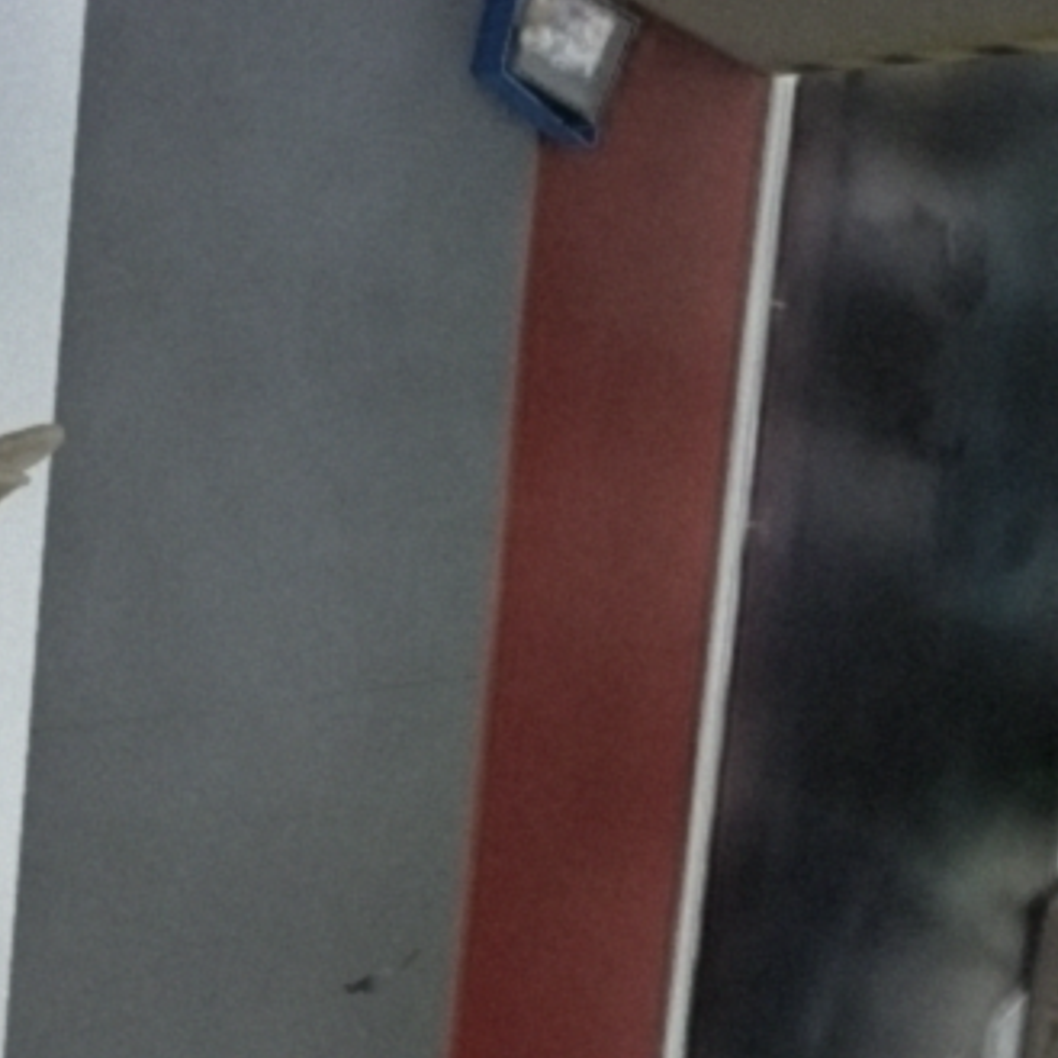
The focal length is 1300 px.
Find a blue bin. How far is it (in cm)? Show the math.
Location: (532, 36)
Edge pixels: (482, 21), (620, 71)
Size in the image = √((620 − 482)² + (71 − 21)²) = 147 px
Actual size ≈ 24.4 cm
Depth = focal length × actual size ÷ size in the image = 1300 × 24.4 ÷ 147 = 215.8 cm
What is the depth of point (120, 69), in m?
1.547
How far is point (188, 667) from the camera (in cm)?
173.4
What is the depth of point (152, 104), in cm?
158.8
